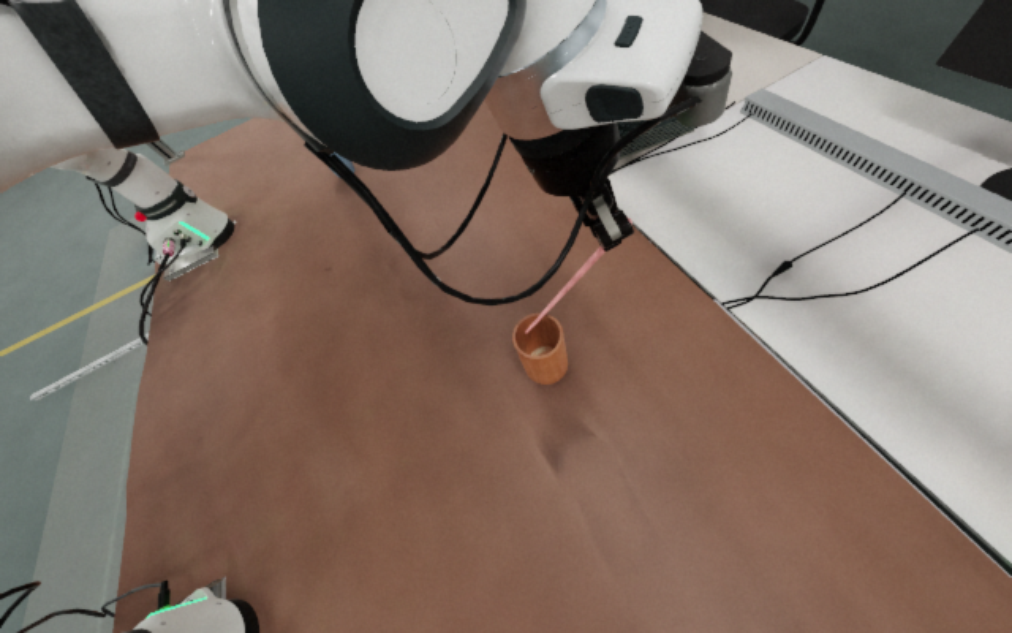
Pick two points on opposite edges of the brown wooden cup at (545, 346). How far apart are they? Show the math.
Real size ≈ 7.5 cm
Edges: (520, 358), (564, 338)
Size in the image = √((564 - 520)² + (358 - 338)²) = 48 px
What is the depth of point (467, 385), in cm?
66.0
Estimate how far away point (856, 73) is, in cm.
85.4
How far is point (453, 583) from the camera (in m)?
0.514
